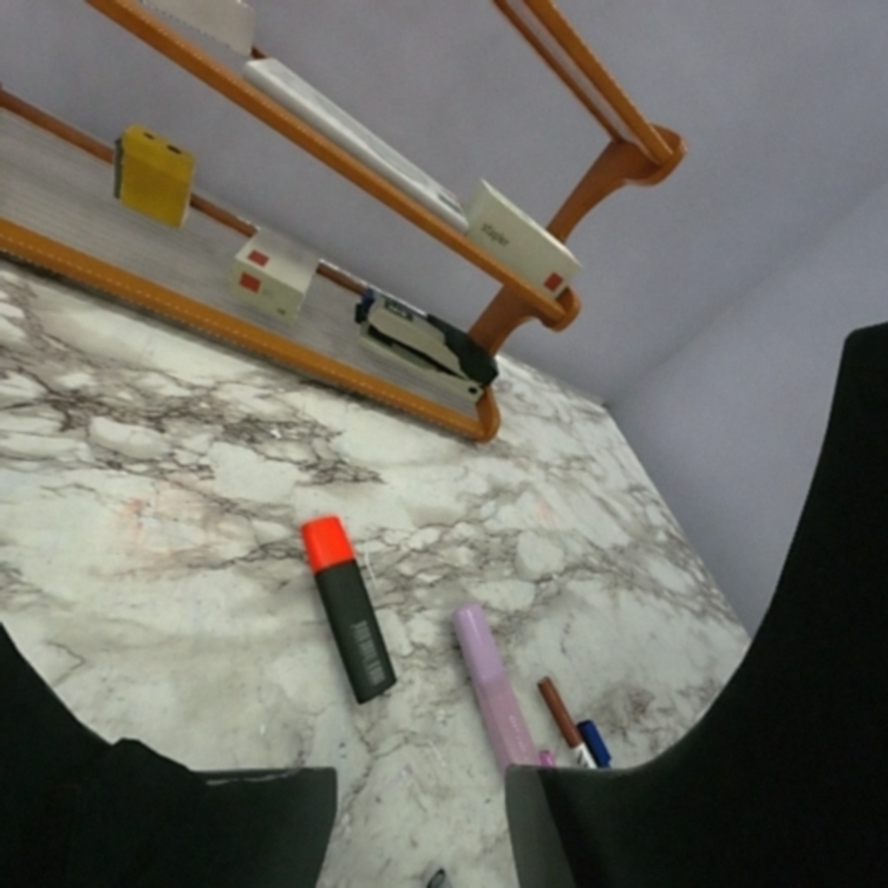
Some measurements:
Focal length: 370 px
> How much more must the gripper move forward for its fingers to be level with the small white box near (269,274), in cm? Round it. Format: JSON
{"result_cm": 22}
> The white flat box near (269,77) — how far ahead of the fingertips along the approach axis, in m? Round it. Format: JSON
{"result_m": 0.16}
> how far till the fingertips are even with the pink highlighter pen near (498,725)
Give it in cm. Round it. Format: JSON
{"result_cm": 13}
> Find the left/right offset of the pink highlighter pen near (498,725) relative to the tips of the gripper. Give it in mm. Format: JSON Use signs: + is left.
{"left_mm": -37}
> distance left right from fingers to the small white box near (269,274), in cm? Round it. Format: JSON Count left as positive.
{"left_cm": 14}
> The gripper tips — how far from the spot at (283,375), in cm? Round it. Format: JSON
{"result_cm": 30}
